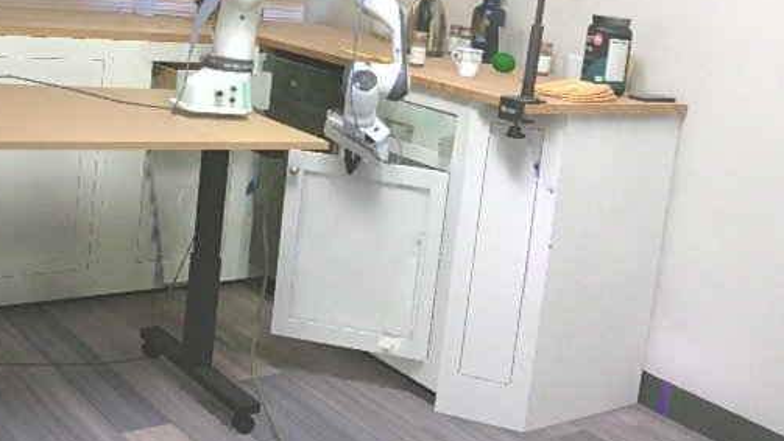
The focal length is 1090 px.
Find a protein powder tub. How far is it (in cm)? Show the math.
Position in the image: (597, 59)
Opposite edges: (583, 56), (629, 63)
Size in pixels = sqrt((629 - 583)^2 + (63 - 56)^2) = 47 px
True size ≈ 13.4 cm
Depth = focal length * true size / size in pixels = 1090 * 13.4 / 47 = 310.8 cm
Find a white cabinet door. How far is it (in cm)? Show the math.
Position in the image: (376, 246)
Opposite edges: (279, 245), (437, 265)
Size in pixels = sqrt((437 - 279)^2 + (265 - 245)^2) = 159 px
True size ≈ 47.0 cm
Depth = focal length * true size / size in pixels = 1090 * 47.0 / 159 = 322.2 cm
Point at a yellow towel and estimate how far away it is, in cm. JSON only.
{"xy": [605, 95], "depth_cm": 303.6}
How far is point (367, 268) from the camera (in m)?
3.176
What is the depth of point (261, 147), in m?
2.649
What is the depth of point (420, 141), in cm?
319.5
